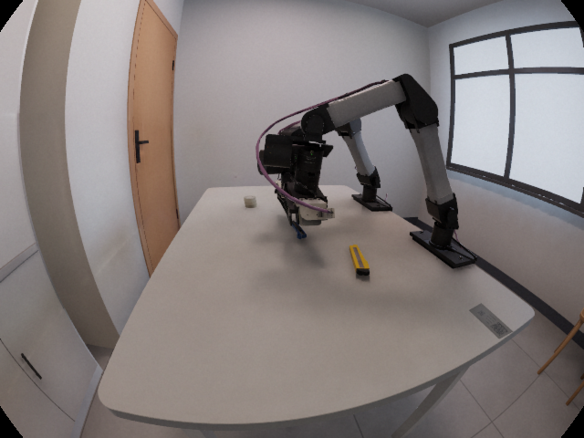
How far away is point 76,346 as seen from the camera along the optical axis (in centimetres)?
63.8

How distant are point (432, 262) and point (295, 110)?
2061 mm

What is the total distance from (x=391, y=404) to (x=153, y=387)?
40.75 inches

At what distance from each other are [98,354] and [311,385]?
1371 millimetres

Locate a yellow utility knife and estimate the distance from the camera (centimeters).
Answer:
(356,254), 55.1 centimeters

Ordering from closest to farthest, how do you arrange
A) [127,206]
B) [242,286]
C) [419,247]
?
[242,286] < [419,247] < [127,206]

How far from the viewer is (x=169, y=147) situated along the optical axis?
6.248ft

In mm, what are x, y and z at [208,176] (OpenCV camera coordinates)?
(-833, -423, 2259)

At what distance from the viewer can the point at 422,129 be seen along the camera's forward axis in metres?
0.451

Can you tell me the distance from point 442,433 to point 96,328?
173.3 centimetres

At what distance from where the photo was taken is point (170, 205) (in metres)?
1.977

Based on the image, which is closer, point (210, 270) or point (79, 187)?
point (210, 270)

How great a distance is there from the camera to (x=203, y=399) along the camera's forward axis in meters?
0.213

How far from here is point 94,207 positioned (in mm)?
833

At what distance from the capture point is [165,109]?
1708 mm

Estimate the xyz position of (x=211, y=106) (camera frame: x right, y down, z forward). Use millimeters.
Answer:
(-776, -1082, 2031)

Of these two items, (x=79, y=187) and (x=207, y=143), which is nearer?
(x=79, y=187)

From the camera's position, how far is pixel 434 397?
46.8 centimetres
